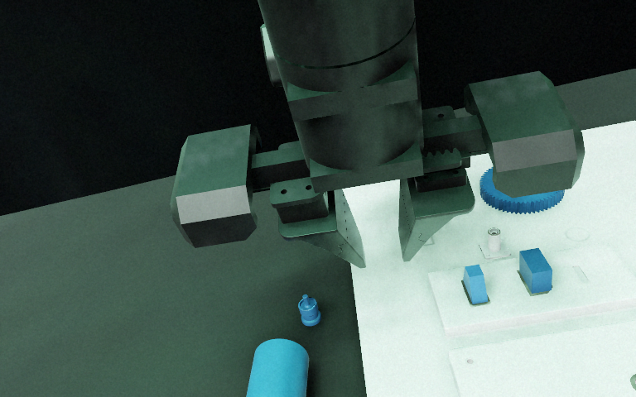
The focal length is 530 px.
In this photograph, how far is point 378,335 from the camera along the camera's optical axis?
0.324 meters

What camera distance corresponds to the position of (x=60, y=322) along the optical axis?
16.07 inches

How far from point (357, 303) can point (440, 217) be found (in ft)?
0.409

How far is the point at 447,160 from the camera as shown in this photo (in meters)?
0.240

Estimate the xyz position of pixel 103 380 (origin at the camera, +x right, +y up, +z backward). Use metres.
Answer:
(-0.142, -0.121, -0.348)

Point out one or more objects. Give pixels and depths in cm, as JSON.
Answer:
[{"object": "blue small block", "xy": [476, 288], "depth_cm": 31.5}, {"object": "blue rectangular block", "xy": [529, 260], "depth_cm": 31.6}, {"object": "small blue cylindrical connector", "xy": [306, 310], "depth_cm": 34.3}]

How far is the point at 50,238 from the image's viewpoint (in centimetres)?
51.9

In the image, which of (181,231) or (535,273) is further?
(535,273)

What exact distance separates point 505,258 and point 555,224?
2.01 inches

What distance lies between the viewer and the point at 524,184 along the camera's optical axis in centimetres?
23.0

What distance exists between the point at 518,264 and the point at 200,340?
21.8cm

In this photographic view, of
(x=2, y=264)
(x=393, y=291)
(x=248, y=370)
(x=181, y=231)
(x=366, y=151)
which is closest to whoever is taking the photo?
(x=366, y=151)

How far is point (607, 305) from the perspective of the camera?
301 mm

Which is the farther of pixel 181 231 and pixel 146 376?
pixel 146 376

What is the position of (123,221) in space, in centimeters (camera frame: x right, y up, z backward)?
(-19.2, -2.2, -51.8)

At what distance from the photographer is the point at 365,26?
0.177m

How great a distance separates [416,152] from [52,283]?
36.8cm

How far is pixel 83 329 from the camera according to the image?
39.5 cm
